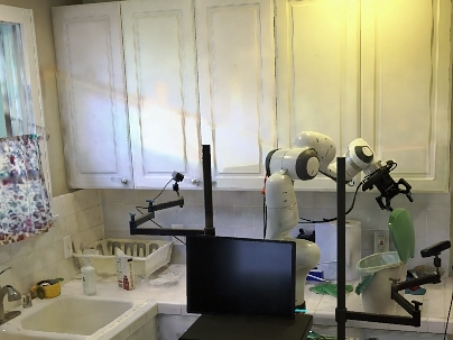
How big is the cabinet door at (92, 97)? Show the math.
True span ≈ 90.6 cm
Edge pixels: (85, 4), (99, 188)
Span in pixels = √((99 − 85)² + (188 − 4)²) = 185 px
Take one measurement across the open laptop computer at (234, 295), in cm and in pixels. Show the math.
True span ≈ 36.9 cm
Edge pixels: (186, 291), (294, 300)
Span in pixels = √((294 − 186)² + (300 − 291)²) = 108 px
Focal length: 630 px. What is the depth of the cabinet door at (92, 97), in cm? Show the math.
Distance = focal length × true span / span in pixels = 630 × 90.6 / 185 = 308.5 cm
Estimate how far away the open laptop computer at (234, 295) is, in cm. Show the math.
Distance = focal length × true span / span in pixels = 630 × 36.9 / 108 = 215.2 cm
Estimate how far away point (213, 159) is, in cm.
303.5
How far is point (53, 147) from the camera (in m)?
3.188
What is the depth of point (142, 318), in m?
2.789
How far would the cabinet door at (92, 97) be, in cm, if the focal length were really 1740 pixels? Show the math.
Distance = focal length × true span / span in pixels = 1740 × 90.6 / 185 = 852.1 cm
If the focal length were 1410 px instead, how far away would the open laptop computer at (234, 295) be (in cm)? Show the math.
Distance = focal length × true span / span in pixels = 1410 × 36.9 / 108 = 481.8 cm
